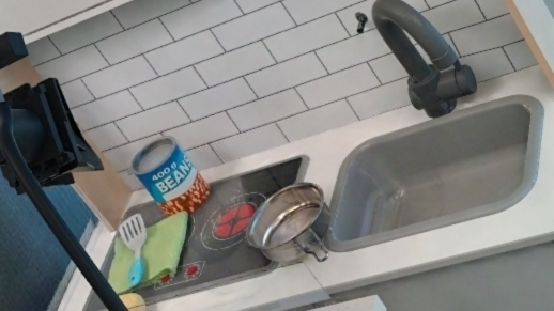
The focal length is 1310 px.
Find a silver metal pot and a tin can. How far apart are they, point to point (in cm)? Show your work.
Silver metal pot: pixel (292, 222), depth ≈ 144.9 cm
Tin can: pixel (170, 181), depth ≈ 156.4 cm
Difference in the image plane ≈ 14.5 cm
Depth difference = 156.4 - 144.9 = 11.5 cm
Total distance = √(difference in the image plane² + depth difference²) = √(14.5² + 11.5²) = 18.5 cm
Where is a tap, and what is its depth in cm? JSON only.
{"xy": [463, 78], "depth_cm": 141.6}
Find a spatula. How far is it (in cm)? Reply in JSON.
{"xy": [134, 270], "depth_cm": 151.8}
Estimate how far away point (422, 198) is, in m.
1.48
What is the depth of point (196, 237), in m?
1.54
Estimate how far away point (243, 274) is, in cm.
142.9
